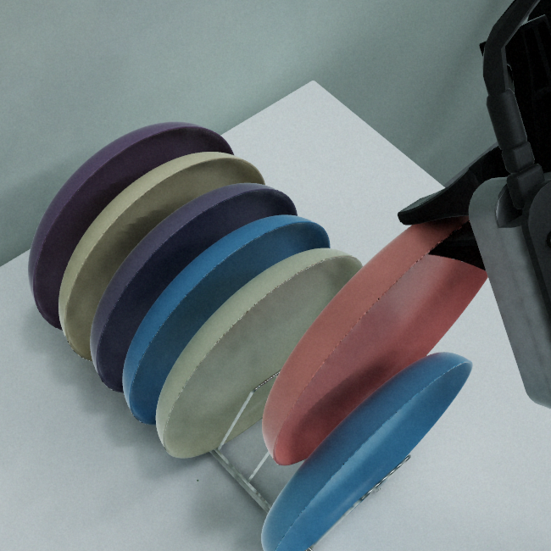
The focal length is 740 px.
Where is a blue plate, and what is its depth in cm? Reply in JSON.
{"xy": [319, 500], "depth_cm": 57.8}
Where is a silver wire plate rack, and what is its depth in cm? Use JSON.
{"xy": [238, 476], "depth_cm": 59.5}
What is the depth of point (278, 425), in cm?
38.1
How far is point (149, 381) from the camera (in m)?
0.559
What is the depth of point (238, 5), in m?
0.655
